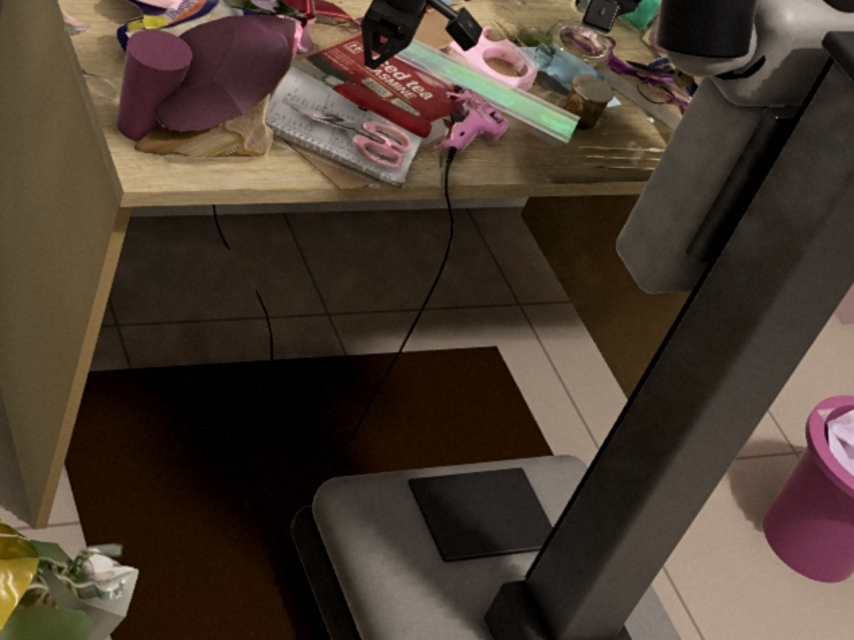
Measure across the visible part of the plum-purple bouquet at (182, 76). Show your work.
Physical size: about 26.4 cm
Opposite edges: (117, 113), (299, 13)
Size in pixels = sqrt((299 - 117)^2 + (113 - 13)^2) = 208 px
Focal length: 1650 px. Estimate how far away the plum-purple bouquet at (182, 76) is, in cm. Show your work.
Distance = focal length * physical size / size in pixels = 1650 * 26.4 / 208 = 209.4 cm
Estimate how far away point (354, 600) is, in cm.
234.4
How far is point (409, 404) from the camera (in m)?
2.871
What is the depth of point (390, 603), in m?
2.309
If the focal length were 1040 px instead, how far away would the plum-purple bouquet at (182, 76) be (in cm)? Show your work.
Distance = focal length * physical size / size in pixels = 1040 * 26.4 / 208 = 132.0 cm
